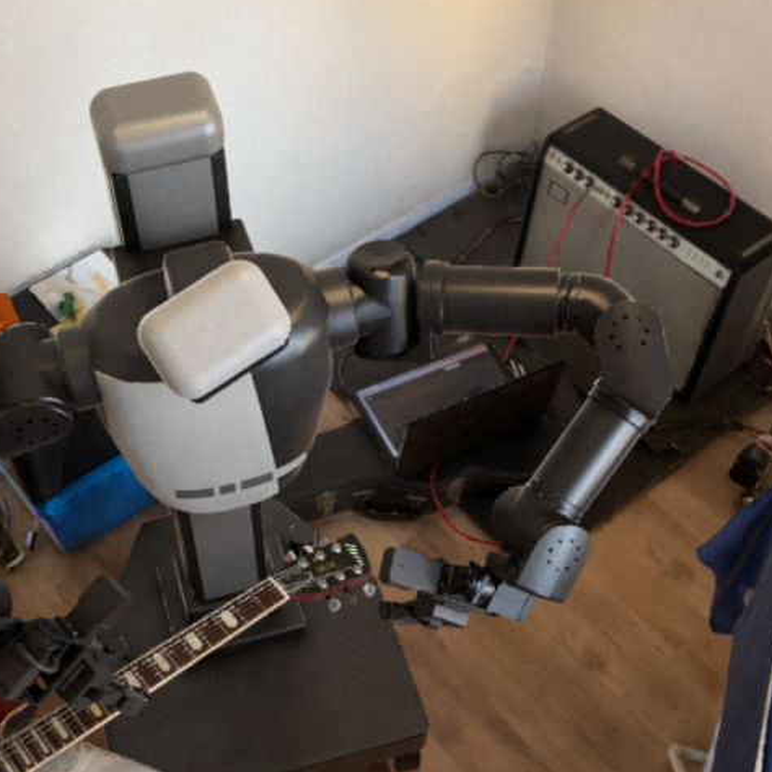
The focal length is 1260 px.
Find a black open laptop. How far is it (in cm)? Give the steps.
Pixel: (412, 435)
Edge pixels: (370, 438), (565, 360)
Apparent size = √((565 - 370)² + (438 - 360)²) = 210 px
Real size ≈ 46.9 cm
Distance from the camera = focal length · real size / apparent size = 1260 · 46.9 / 210 = 281.4 cm
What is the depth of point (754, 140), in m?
2.966
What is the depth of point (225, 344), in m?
1.359
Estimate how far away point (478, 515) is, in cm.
288.4
